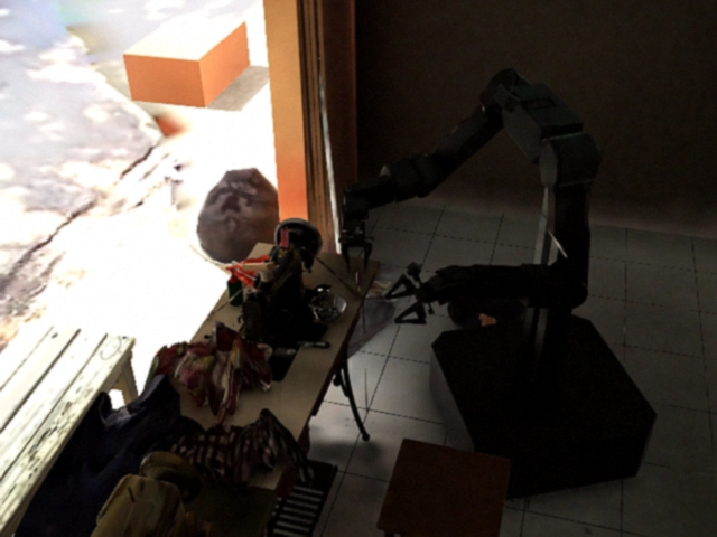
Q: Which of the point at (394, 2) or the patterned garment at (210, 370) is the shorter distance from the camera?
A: the patterned garment at (210, 370)
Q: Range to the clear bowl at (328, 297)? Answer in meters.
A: approx. 2.18 m
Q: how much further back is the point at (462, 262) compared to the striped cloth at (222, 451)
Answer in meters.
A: approx. 1.96 m
